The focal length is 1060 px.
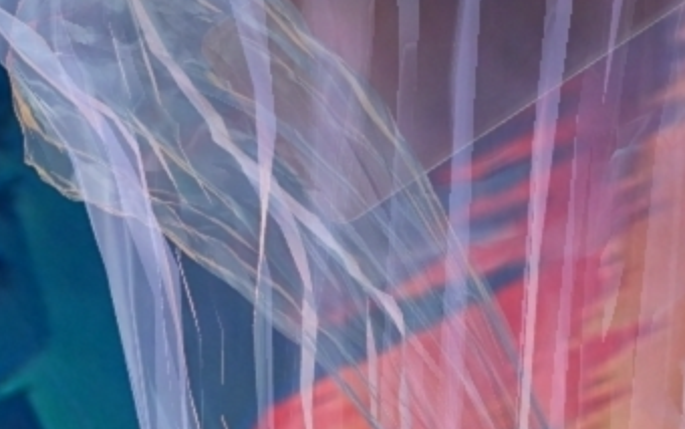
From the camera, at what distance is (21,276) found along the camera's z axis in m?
0.26

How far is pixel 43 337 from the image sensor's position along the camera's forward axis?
26.6cm

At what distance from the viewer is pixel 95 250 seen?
261 mm

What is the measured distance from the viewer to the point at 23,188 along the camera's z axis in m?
0.26
